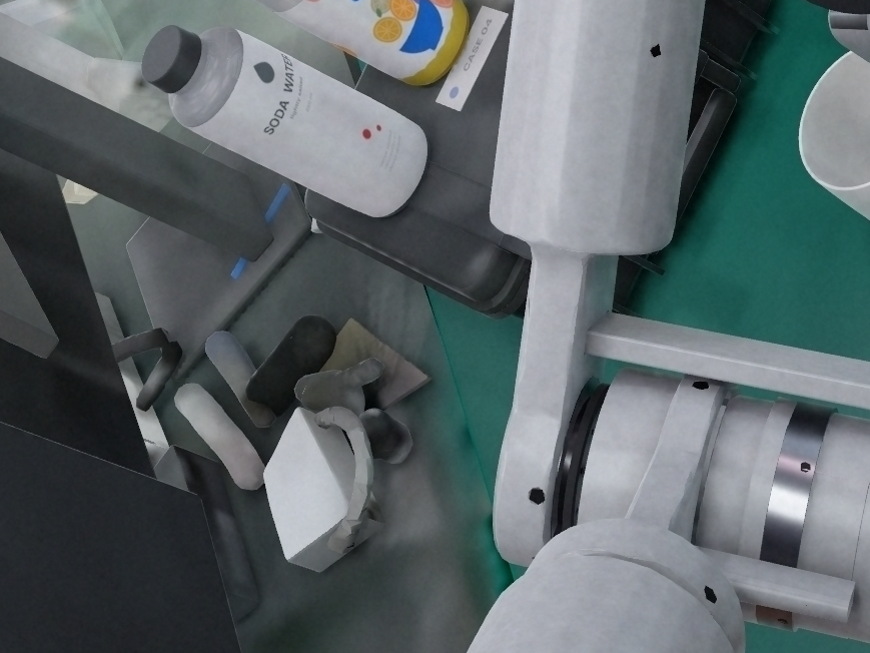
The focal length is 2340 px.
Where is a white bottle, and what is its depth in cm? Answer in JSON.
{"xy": [226, 89], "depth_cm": 134.7}
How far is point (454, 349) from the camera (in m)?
1.553
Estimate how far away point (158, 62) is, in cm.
134.9
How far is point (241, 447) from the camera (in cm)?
165.0
